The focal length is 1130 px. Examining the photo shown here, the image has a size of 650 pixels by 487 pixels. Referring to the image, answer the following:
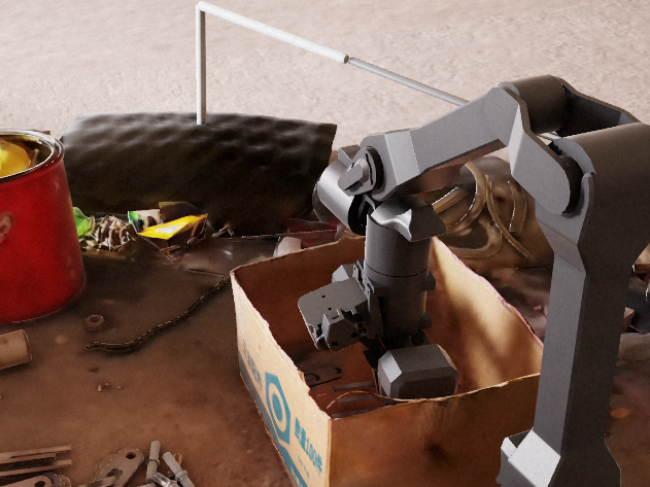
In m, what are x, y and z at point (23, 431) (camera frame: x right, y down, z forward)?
(-0.287, 0.179, 1.060)

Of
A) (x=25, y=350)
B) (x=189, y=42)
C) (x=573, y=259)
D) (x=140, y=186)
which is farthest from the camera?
(x=189, y=42)

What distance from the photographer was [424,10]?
2.112 metres

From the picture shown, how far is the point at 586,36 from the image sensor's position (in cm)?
202.7

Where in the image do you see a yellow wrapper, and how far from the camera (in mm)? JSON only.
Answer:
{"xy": [164, 237], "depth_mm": 1311}

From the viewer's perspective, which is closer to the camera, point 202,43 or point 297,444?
point 297,444

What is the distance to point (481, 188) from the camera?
1336 millimetres

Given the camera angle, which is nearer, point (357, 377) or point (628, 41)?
point (357, 377)

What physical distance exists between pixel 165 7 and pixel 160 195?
0.786 m

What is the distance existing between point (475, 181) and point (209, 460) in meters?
0.522

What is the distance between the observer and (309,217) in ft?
4.701

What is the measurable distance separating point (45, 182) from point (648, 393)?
652 millimetres

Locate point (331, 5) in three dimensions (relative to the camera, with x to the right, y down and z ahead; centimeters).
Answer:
(1.1, -44.7, 211.7)

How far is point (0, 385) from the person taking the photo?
1.117 m

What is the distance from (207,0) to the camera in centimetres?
211.6

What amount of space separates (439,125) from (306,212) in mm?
594

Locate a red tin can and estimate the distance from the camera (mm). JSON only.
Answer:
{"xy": [46, 278], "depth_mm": 1199}

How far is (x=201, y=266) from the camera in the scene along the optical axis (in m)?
1.314

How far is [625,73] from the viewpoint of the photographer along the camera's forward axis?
1886 millimetres
